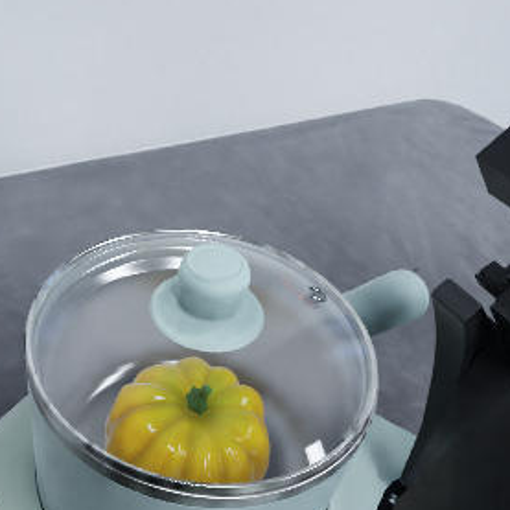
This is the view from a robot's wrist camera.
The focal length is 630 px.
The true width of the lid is 15.2 centimetres.
